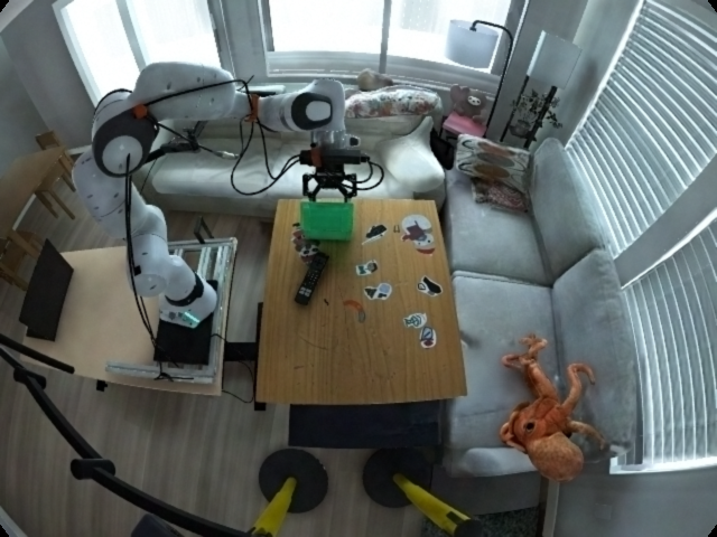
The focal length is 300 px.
How do the black remote control located at [312, 272] and the pink box located at [469, 126] compare, which is closer to the camera? -> the black remote control
How long would a straight line from the flowered pillow located at [390, 95] to the patterned cushion located at [480, 153] be? -> about 2.0ft
Calculate the distance from the black remote control located at [312, 272] to the pink box located at [469, 126]. -> about 5.3ft
Compare the depth of the spot at pixel [596, 377] and the patterned cushion located at [480, 153]; which is closer to the camera? -> the spot at pixel [596, 377]
Relative to the camera, is the flowered pillow located at [390, 95] farther off than the spot at pixel [54, 295]? -> yes
camera to the spot at pixel [129, 453] distance pls -> about 3.9ft
Tell me the distance between the camera and the spot at pixel [33, 286]. -> about 2.2ft
Which is closer to where the photo was taken from, the spot at pixel [300, 474] or the spot at pixel [374, 109]? -> the spot at pixel [300, 474]
